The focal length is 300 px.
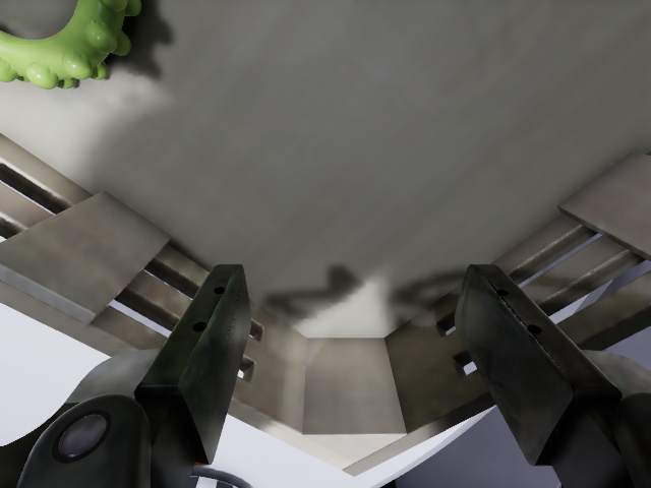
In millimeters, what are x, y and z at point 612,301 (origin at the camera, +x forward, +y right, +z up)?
(92, 89, -18)

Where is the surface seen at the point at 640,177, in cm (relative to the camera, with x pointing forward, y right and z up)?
(10.5, 11.1, 2.4)

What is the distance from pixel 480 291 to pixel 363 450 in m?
0.09

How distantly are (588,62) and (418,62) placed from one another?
57 millimetres

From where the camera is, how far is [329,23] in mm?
94

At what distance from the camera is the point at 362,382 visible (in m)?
0.14

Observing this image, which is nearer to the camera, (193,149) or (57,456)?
(57,456)

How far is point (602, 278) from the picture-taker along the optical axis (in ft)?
0.34

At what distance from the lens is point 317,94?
10.3 centimetres

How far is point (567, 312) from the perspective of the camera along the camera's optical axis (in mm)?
157

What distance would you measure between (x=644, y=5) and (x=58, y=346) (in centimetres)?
28.8

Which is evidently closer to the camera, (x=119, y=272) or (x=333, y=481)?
(x=119, y=272)

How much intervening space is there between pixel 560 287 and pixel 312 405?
4.18 inches

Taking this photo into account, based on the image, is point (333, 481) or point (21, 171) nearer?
point (21, 171)

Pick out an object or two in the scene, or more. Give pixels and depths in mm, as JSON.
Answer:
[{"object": "lime green ring", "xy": [42, 63], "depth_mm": 88}]

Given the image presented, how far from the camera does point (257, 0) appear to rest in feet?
0.30

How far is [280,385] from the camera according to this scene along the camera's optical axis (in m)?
0.12

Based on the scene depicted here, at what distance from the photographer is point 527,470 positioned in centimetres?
102.6
